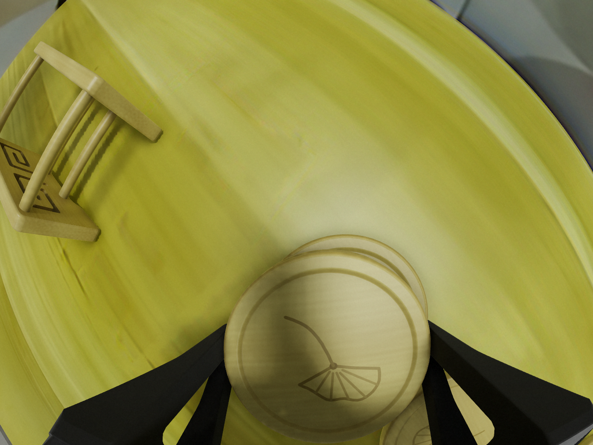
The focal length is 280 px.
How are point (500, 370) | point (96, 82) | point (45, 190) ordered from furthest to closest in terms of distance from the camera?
point (45, 190)
point (96, 82)
point (500, 370)

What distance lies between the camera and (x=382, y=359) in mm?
90

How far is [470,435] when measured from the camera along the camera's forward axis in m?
0.066

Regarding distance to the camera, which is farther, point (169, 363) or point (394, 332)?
point (394, 332)

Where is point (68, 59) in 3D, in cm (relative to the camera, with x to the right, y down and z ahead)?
(-11.2, -8.0, 8.9)

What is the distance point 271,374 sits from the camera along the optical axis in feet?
0.302

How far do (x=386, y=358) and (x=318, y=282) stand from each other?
0.125ft

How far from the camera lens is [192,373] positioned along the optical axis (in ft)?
0.228

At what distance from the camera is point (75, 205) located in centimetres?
13.7

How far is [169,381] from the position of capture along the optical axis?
60 millimetres

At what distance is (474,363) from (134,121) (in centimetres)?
16.9

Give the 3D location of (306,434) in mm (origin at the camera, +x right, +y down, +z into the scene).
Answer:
(4, 81, 86)

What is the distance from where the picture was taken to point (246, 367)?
93 millimetres

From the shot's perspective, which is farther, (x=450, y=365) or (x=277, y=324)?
(x=277, y=324)

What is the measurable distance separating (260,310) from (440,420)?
0.078m

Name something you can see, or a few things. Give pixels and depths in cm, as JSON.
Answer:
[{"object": "tan wooden coaster", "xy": [346, 323], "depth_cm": 9.3}, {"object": "light wooden coaster holder", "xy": [28, 181], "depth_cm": 10.8}]

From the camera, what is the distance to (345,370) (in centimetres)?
9.0

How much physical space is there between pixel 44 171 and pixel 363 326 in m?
0.147
